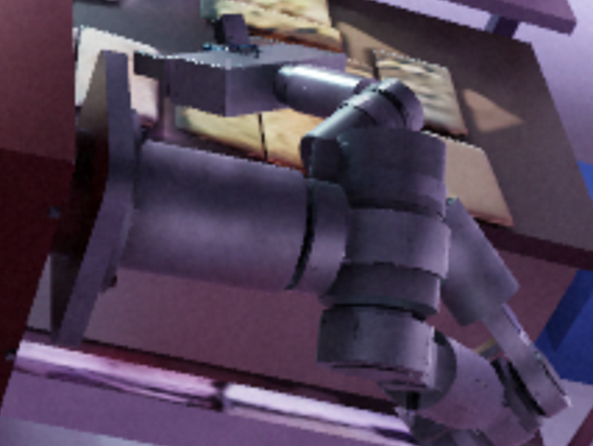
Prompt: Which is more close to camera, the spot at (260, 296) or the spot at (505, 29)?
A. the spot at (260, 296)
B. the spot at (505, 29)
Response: A

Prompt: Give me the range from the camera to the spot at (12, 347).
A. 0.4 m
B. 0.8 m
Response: B

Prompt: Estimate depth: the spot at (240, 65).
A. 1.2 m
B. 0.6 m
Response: A

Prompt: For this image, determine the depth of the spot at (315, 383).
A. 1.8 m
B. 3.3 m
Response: A

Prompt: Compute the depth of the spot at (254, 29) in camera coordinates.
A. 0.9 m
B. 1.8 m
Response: B

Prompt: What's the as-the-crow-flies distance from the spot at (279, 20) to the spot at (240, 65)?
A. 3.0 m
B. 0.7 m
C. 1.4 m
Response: B

